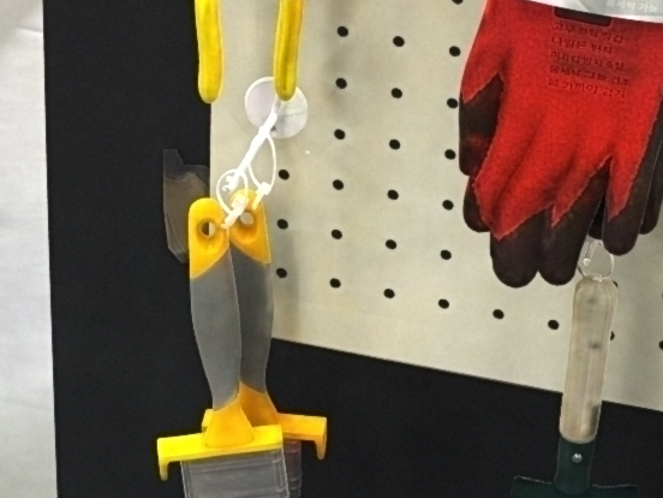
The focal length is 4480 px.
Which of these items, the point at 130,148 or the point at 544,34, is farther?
the point at 130,148

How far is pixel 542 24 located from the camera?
207.3 cm

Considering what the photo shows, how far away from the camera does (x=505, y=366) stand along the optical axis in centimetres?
228.7

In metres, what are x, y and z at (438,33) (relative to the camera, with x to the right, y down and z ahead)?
(0.053, -0.106, 2.205)

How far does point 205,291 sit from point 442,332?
0.461ft

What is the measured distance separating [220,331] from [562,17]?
27.2 cm

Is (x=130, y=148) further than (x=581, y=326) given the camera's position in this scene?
Yes

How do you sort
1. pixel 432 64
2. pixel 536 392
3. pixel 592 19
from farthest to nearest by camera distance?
1. pixel 536 392
2. pixel 432 64
3. pixel 592 19

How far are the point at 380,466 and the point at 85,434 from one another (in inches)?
6.55

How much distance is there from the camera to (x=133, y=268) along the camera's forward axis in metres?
2.393

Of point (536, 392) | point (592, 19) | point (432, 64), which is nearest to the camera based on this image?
point (592, 19)

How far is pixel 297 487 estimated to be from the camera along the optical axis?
7.634 ft

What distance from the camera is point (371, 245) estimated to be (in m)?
2.278

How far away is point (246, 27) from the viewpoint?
2239mm

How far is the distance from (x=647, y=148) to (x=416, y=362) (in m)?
0.267

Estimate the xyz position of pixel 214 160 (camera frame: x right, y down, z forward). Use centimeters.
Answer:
(-6.0, -4.5, 228.3)

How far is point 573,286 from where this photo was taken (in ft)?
7.386

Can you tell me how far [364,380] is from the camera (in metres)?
2.393

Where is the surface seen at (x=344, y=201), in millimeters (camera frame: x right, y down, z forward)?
(6, -24, 2270)

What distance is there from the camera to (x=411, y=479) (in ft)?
7.935

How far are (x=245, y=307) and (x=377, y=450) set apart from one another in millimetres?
180

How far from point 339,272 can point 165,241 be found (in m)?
0.128

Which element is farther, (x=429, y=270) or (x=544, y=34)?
(x=429, y=270)
